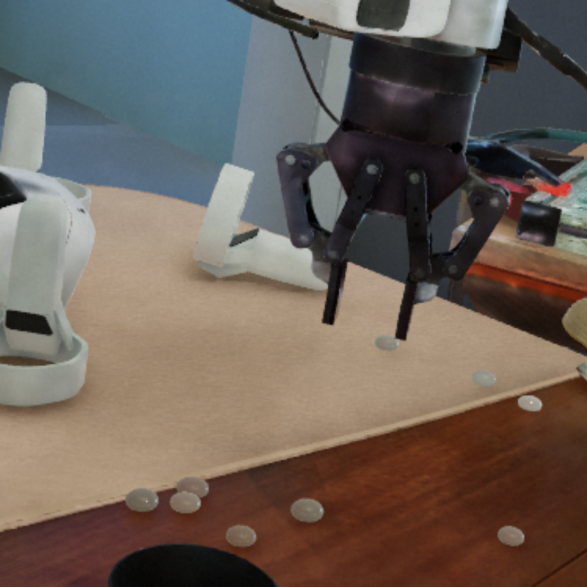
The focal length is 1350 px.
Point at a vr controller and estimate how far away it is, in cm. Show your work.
Pixel: (44, 322)
Opposite edges: (11, 404), (35, 194)
Size in the image = √((35 − 11)² + (404 − 194)²) = 211 px
Actual size ≈ 14.1 cm
Depth = focal length × actual size / size in the image = 1350 × 14.1 / 211 = 90.2 cm
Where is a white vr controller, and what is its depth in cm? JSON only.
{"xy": [233, 251], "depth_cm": 121.0}
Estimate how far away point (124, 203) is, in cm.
140.6
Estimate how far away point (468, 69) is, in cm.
75.5
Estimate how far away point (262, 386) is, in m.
1.008
